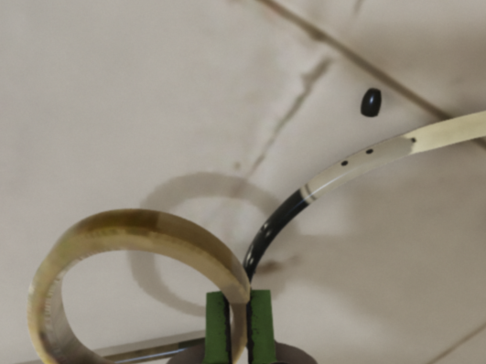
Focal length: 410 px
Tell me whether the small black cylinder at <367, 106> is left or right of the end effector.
right
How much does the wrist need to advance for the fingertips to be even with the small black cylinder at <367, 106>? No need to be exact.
0.03 m
